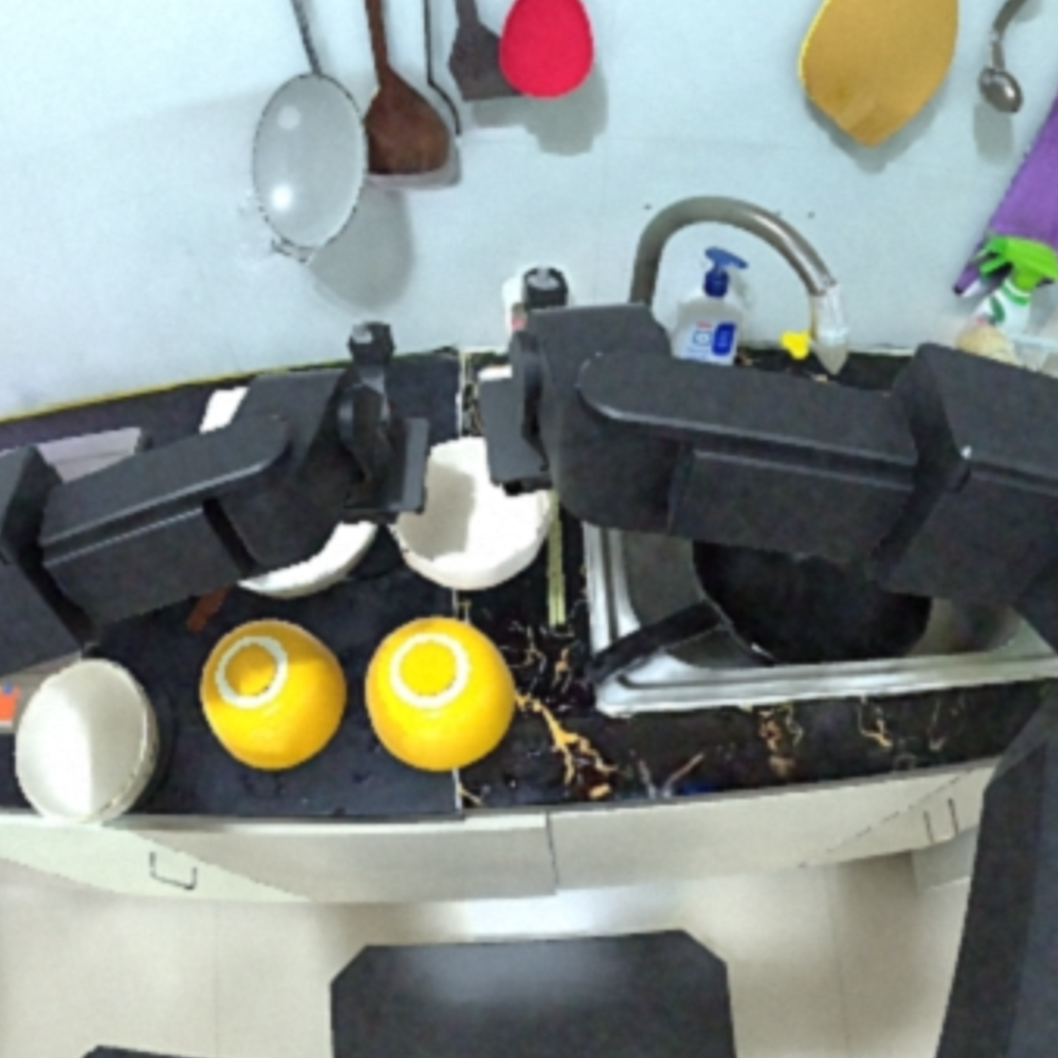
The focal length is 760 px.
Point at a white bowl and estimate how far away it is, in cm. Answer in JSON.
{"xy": [107, 769], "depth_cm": 61.7}
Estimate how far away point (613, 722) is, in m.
0.675
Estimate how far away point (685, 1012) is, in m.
1.020
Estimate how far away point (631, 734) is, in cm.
67.1
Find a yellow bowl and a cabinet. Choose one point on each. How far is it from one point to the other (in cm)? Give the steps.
Yellow bowl: at (447, 703), depth ≈ 60.4 cm
Cabinet: at (123, 841), depth ≈ 69.5 cm
Gap in the image plane ≈ 43.6 cm
Depth gap = 69.5 − 60.4 = 9.1 cm
Total distance = √(gap in the image plane² + depth gap²) = √(43.6² + 9.1²) = 44.5 cm
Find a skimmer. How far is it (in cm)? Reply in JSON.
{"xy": [310, 163], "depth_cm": 60.0}
